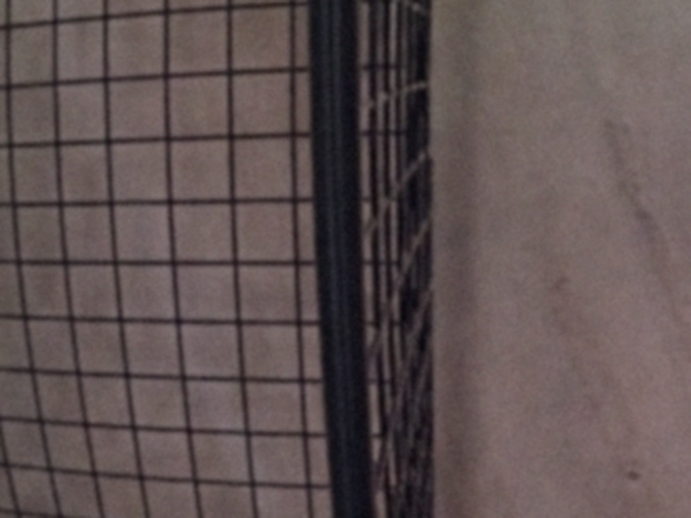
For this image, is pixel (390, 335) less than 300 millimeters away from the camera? Yes.
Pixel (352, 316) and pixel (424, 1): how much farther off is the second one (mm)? 75 millimeters.
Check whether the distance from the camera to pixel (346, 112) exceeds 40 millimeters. Yes.
